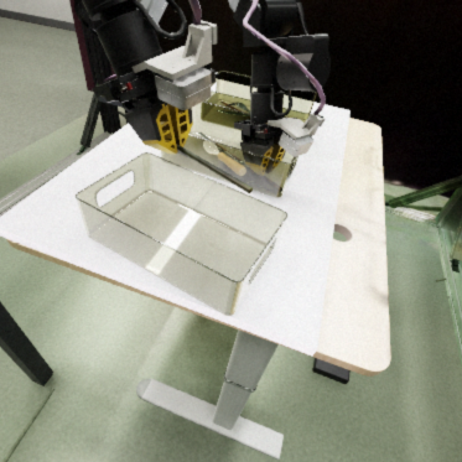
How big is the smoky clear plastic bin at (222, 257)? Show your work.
Physical size ≈ 27.4 cm
Opposite edges: (103, 177), (264, 268)
Size in pixels = sqrt((264 - 103)^2 + (268 - 177)^2) = 185 px
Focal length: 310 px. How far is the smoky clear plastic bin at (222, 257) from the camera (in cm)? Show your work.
Distance = focal length * physical size / size in pixels = 310 * 27.4 / 185 = 45.9 cm
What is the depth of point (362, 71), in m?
1.537
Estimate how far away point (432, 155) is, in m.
1.711
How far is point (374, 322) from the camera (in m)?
0.440
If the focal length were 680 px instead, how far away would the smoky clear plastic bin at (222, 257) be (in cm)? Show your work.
Distance = focal length * physical size / size in pixels = 680 * 27.4 / 185 = 100.7 cm
